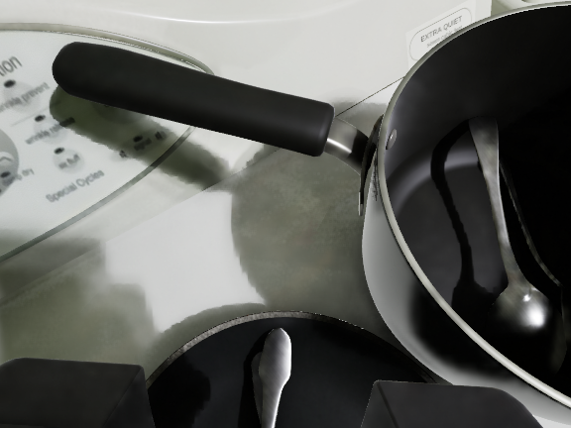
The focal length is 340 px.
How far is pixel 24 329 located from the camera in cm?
24.8

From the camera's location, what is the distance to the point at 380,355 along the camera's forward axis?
0.197m

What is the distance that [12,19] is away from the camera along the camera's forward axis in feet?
0.602

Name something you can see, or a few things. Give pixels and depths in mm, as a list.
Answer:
- silver utensil (279, 355): 204 mm
- silver spoon (530, 325): 192 mm

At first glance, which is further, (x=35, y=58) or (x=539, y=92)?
(x=539, y=92)

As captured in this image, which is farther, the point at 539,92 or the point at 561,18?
the point at 539,92

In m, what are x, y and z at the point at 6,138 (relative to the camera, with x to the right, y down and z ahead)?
(-0.173, -0.047, 0.208)

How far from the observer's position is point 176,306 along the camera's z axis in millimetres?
245

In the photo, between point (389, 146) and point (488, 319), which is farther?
point (488, 319)

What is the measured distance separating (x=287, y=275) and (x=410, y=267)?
0.131 metres

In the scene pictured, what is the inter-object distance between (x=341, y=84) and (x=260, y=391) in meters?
0.238

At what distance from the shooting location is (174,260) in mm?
260

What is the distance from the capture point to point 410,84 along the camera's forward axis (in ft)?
0.548

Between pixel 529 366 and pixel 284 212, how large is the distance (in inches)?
6.97

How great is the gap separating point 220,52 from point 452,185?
19.2cm

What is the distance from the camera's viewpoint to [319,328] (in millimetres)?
205

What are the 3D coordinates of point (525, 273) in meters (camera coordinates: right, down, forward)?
(0.157, 0.039, 0.229)

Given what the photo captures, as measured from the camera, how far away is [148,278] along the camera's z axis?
256 mm
